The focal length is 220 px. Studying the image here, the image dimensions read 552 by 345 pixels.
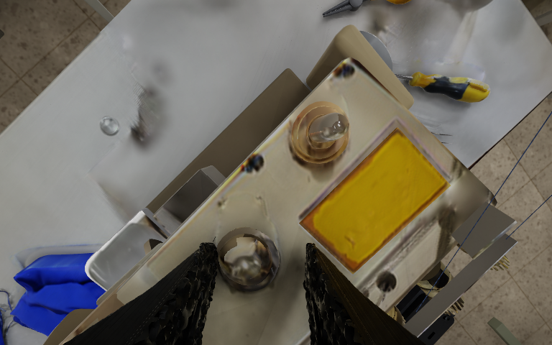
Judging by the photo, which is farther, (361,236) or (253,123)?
(253,123)

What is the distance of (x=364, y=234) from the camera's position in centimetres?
10.1

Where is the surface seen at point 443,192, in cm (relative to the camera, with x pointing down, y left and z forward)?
(1.0, -7.8, 10.3)

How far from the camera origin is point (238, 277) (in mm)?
90

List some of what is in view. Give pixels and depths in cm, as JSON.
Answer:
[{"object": "yellow handled pliers", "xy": [351, 6], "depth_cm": 29.6}]

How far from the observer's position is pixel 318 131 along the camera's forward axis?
76 millimetres

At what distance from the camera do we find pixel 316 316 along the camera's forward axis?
0.249 feet

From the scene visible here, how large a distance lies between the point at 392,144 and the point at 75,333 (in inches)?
6.33

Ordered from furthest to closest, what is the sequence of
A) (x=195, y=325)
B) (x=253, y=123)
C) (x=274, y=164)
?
1. (x=253, y=123)
2. (x=274, y=164)
3. (x=195, y=325)

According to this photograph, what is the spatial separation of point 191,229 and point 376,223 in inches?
3.25

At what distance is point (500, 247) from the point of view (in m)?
0.091

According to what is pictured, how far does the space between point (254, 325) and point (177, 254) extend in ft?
0.157

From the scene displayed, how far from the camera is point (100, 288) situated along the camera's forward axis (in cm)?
28.1

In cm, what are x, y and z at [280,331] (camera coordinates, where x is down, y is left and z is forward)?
(7.4, -0.2, 10.3)

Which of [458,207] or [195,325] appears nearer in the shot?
[195,325]

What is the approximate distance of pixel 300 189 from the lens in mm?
98

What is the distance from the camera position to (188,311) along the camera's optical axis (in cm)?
6.5

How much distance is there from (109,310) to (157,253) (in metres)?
0.032
